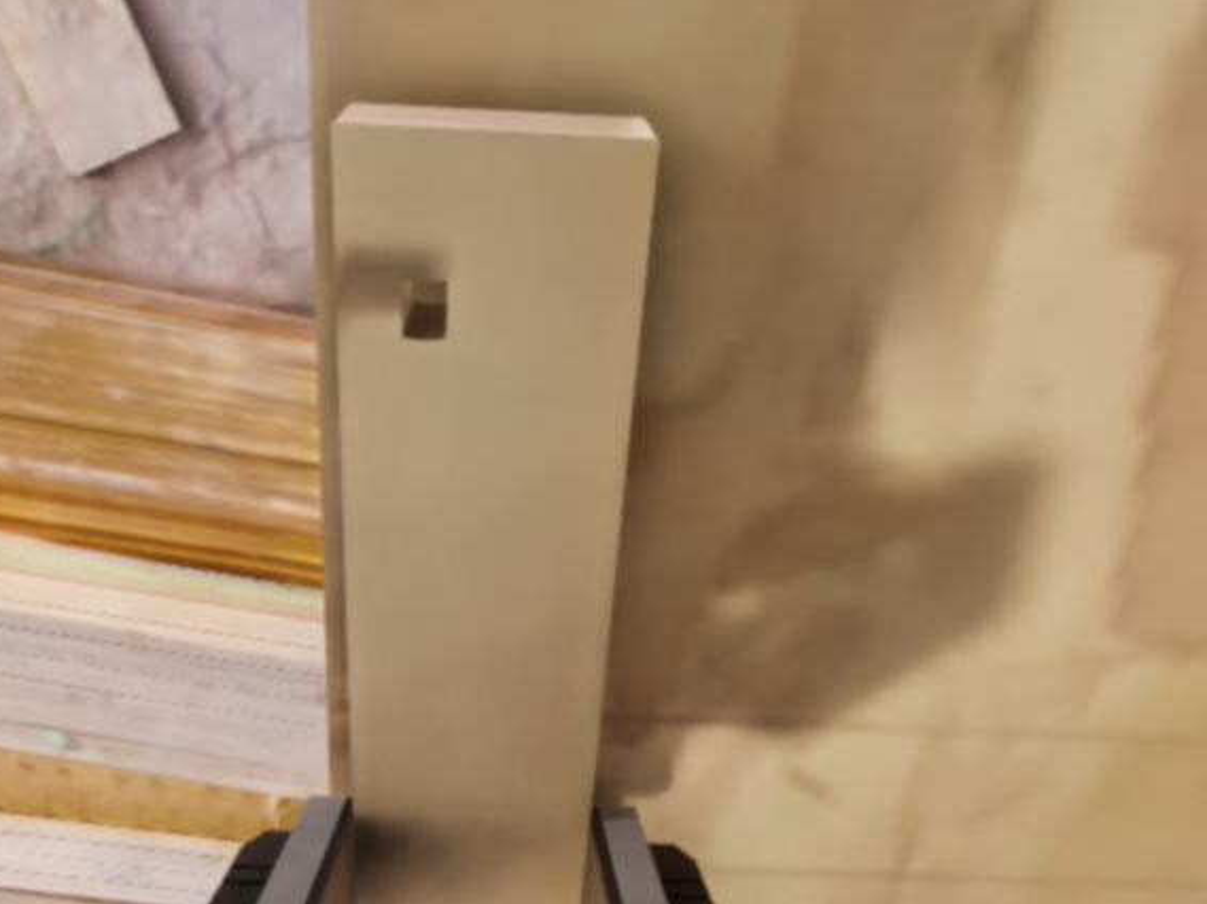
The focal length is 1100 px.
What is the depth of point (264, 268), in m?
0.963
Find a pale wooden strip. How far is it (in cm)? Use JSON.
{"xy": [488, 680], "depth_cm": 13.1}
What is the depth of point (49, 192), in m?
0.929
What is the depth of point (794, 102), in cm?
11.8
